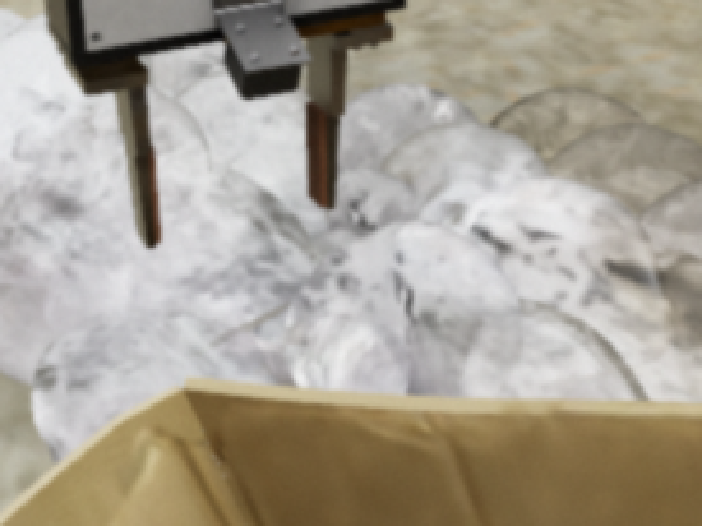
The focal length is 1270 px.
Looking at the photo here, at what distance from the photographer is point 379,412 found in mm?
442

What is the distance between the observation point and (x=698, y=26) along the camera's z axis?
1200mm

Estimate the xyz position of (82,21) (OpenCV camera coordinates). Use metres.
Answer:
(-0.100, -0.090, 0.462)

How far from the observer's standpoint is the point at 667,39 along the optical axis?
1180 mm

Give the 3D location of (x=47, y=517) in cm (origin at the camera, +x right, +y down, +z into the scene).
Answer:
(-11.3, 9.5, 47.5)

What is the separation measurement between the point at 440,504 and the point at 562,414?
67 millimetres

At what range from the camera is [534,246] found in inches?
28.17

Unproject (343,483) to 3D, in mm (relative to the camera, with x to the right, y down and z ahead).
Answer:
(-4, 78, 469)

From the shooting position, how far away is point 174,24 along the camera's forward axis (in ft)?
1.571

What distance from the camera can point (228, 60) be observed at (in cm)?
48.6

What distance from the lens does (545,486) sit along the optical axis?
417 millimetres

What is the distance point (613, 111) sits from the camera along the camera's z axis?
3.070 ft

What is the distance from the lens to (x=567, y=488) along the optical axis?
41.2 cm
